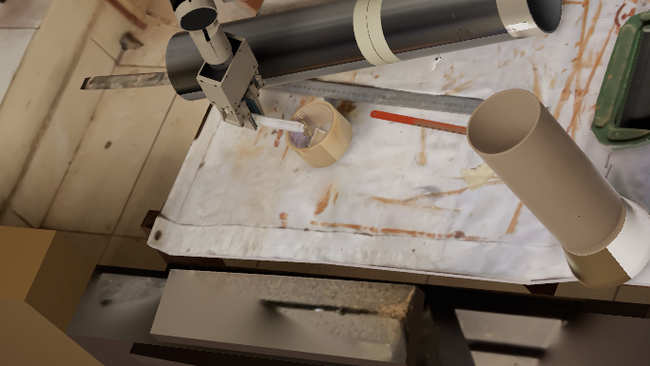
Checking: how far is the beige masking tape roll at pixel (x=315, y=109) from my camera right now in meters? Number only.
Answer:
4.25
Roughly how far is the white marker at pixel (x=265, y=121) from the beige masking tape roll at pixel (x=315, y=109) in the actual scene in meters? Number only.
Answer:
0.08
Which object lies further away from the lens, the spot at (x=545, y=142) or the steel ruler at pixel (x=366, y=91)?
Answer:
steel ruler at pixel (x=366, y=91)
